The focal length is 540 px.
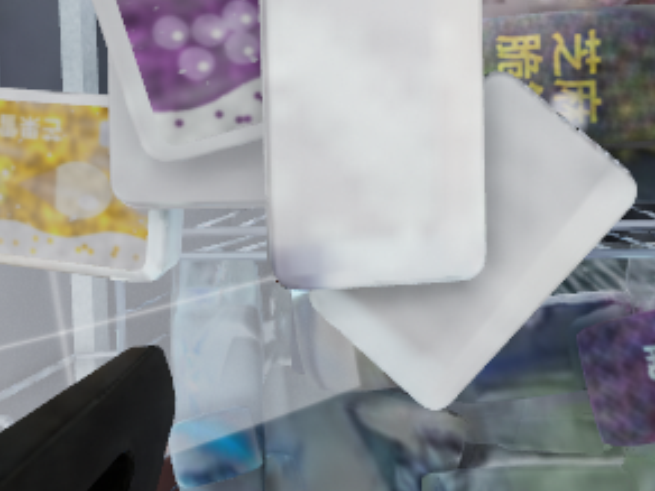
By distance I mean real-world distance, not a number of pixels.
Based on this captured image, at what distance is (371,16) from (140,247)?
0.108 meters

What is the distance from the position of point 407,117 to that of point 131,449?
9.3 cm

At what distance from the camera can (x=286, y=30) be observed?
0.132 metres

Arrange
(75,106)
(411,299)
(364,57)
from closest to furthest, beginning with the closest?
(364,57), (411,299), (75,106)

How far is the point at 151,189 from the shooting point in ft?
0.548

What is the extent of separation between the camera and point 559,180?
0.148m

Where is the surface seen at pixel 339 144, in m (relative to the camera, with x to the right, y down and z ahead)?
(0.004, -0.027, 0.137)

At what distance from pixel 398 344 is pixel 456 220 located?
47mm

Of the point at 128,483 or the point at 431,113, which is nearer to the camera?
the point at 128,483

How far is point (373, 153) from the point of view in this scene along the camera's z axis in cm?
13.8

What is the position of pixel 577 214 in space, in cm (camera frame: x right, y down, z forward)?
(7.3, -1.0, 14.8)

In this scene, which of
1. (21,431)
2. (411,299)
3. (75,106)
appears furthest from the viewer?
(75,106)

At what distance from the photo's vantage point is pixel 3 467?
0.064 m

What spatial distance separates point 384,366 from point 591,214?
0.253ft

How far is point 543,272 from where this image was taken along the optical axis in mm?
154

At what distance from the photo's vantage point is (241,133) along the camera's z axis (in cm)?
15.0

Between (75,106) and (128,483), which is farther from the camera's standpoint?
(75,106)

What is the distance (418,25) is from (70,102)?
0.399 ft

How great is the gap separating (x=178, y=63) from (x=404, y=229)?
7.5 cm

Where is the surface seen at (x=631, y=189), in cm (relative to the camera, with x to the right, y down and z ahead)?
(8.8, -1.7, 14.3)

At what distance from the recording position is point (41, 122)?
0.637ft

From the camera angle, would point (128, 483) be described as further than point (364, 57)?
No

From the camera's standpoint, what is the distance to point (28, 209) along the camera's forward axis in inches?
7.92
